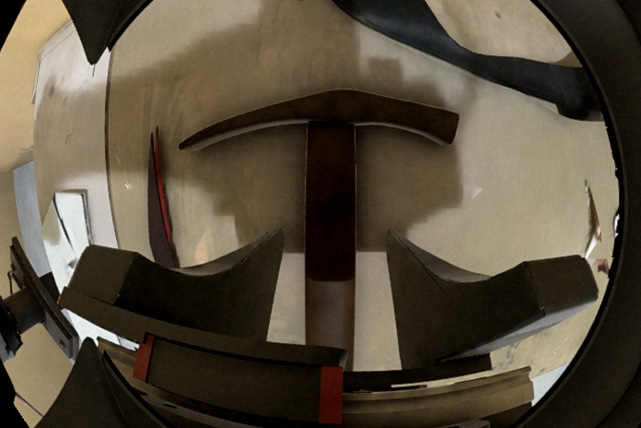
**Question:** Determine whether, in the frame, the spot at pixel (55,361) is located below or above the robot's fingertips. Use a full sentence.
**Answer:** The spot at pixel (55,361) appears below the robot's fingertips in the frame.

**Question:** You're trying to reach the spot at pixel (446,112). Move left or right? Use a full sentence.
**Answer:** To bring the tool in line with the spot at pixel (446,112), nudge it right.

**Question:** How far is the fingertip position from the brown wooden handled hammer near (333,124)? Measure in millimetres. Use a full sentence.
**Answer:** Measured at the fingertips, my distance to the brown wooden handled hammer near (333,124) is 56 millimetres.

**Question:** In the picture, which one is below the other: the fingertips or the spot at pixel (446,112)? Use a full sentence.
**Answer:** In the picture, the fingertips are below the spot at pixel (446,112).

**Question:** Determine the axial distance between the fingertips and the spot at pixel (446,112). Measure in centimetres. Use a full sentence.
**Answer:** The forward offset of the spot at pixel (446,112) from the gripper's fingertips along the gripper's pointing direction is 4.0 centimetres.

